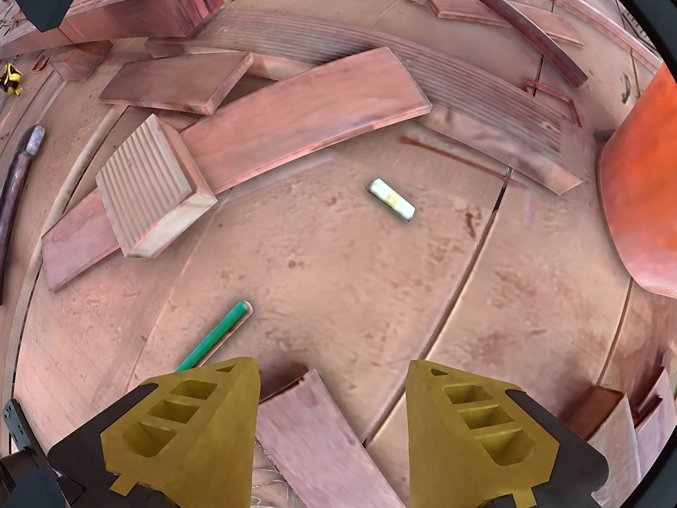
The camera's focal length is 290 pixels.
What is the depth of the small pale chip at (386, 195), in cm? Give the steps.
Actual size ≈ 4.0 cm
Edges: (370, 183), (412, 214)
Apparent size = √((412 - 370)² + (214 - 183)²) = 52 px
Distance = focal length × actual size / apparent size = 290 × 4.0 / 52 = 22.3 cm
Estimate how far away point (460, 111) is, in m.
0.195
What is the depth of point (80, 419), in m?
0.194
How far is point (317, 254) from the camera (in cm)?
21.7
